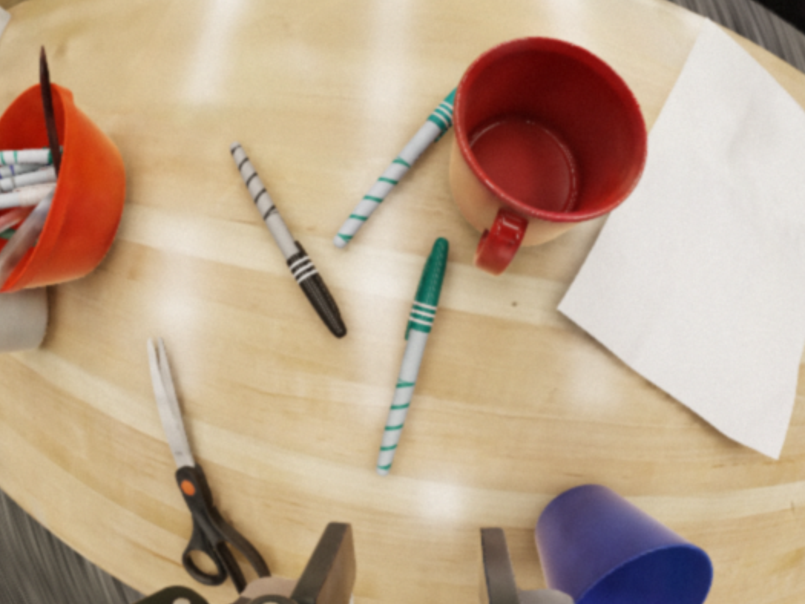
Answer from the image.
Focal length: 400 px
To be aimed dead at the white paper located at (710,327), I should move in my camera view up.
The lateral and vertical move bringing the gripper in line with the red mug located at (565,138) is 8.0 cm right and 16.9 cm up.
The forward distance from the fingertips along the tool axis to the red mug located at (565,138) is 12.1 cm.
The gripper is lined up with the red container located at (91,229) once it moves 21.5 cm left and 11.3 cm up.
